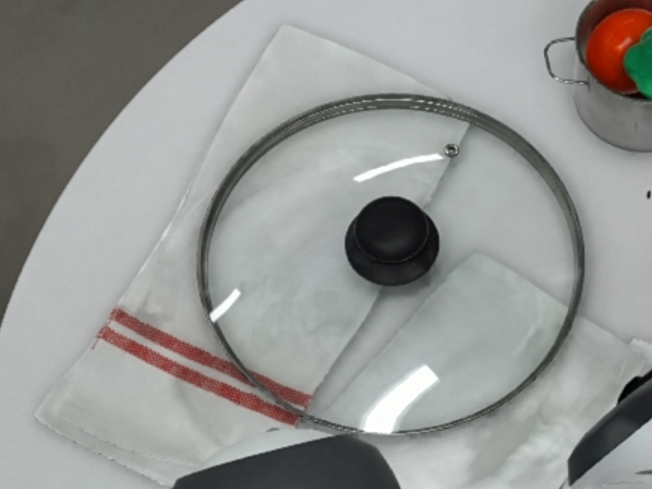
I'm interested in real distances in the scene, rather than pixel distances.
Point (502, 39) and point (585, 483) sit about 2 feet from each other.
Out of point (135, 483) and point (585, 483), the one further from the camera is point (135, 483).
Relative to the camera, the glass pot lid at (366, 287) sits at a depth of 6 feet.
